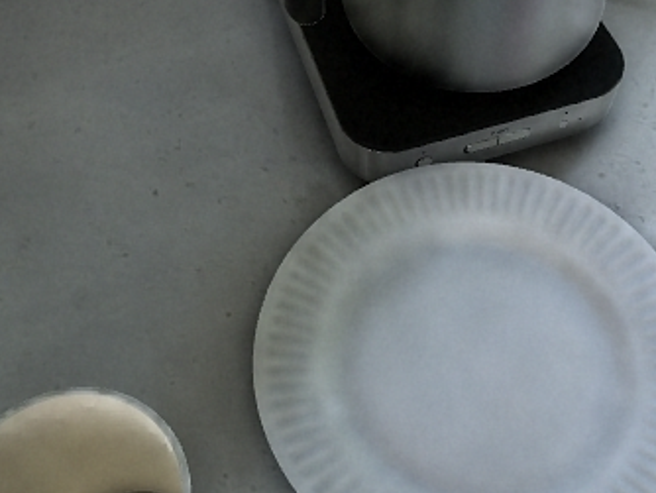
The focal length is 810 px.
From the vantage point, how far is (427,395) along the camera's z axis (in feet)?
1.344

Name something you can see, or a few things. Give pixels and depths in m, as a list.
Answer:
- white paper plate (456, 295): 0.437 m

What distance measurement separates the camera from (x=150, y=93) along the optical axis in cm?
51.9

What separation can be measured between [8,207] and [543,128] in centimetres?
31.6

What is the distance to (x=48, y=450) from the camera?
0.330 m

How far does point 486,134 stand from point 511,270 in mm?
78

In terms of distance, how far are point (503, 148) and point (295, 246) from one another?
5.42 inches

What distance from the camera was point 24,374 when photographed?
0.427 m

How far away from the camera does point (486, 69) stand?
1.406 ft

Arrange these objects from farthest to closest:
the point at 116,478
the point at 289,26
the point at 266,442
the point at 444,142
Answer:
the point at 289,26, the point at 444,142, the point at 266,442, the point at 116,478

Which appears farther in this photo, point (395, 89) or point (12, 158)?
point (12, 158)

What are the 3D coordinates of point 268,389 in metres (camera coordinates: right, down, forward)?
(-0.029, 0.071, 0.402)

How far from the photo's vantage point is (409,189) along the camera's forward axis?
0.453 metres

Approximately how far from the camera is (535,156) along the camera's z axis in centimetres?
48.2

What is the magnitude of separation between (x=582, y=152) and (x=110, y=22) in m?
0.323

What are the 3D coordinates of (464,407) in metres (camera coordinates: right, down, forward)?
(0.068, 0.080, 0.406)

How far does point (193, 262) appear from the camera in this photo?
45.6cm

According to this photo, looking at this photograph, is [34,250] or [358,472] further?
[34,250]
